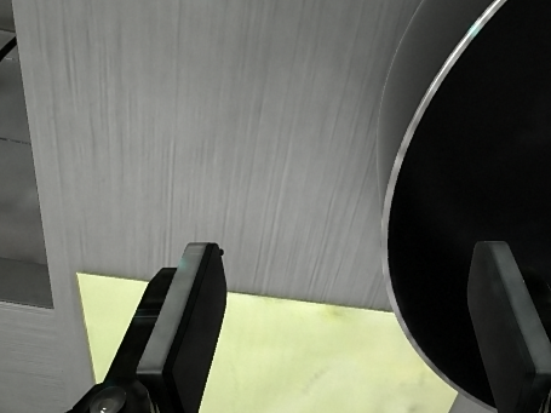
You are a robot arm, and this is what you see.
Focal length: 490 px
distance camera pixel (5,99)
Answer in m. 0.637 meters
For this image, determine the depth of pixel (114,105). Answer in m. 0.268 meters
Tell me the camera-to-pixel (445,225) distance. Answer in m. 0.270 meters
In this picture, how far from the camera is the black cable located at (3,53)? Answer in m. 0.614 meters
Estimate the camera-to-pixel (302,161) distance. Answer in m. 0.273 meters
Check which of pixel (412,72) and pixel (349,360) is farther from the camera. Pixel (349,360)
